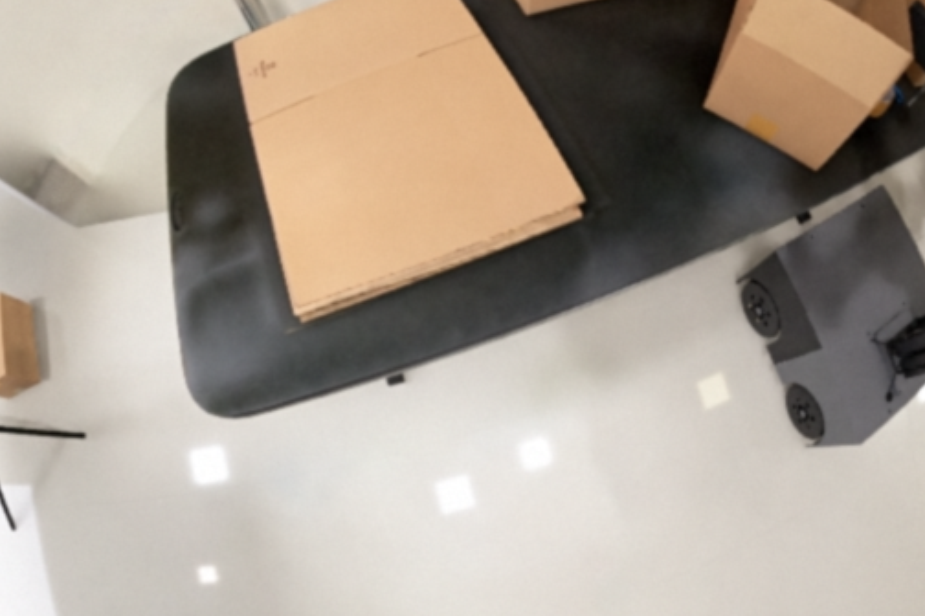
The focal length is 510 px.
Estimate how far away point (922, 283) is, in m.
0.913
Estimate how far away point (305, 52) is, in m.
0.894
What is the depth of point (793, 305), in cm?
103.4
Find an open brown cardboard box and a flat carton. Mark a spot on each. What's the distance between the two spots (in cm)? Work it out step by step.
Open brown cardboard box: pixel (802, 74), depth ~ 54.7 cm
Flat carton: pixel (397, 85), depth ~ 82.2 cm
Gap in the image plane ~ 59.1 cm
Depth gap = 82.2 - 54.7 = 27.5 cm
Straight-line distance = sqrt(gap in the image plane**2 + depth gap**2) = sqrt(59.1**2 + 27.5**2) = 65.2 cm
